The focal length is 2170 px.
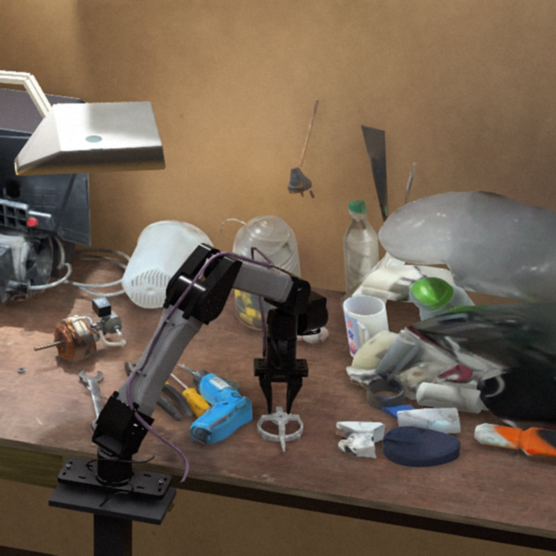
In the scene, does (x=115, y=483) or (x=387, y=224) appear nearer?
(x=115, y=483)

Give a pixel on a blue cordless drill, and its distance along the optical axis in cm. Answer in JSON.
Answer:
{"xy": [225, 402], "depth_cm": 415.4}

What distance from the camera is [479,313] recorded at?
13.990 feet

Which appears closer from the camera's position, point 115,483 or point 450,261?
point 115,483

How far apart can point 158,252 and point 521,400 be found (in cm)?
86.2

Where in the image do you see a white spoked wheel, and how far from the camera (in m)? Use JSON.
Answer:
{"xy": [280, 414], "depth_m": 4.150}

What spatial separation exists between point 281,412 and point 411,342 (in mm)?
301

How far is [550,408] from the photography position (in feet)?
13.56

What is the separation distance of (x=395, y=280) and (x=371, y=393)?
27.2cm

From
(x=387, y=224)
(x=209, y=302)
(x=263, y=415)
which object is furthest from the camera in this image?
(x=387, y=224)

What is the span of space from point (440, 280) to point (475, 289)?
0.13 metres

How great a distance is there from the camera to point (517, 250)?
438.6cm

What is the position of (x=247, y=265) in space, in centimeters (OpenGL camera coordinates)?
(-5.6, 2.3, -394.0)

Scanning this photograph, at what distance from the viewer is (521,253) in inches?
172.53

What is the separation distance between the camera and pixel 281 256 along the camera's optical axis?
4.38 meters

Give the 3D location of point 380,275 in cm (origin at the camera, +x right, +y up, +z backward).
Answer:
(20.8, 0.4, -439.1)

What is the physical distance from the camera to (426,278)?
431.5 cm

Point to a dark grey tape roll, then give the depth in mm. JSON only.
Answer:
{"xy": [381, 383], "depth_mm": 4283}

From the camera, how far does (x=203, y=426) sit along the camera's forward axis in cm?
409.1

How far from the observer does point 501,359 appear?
421.2 centimetres
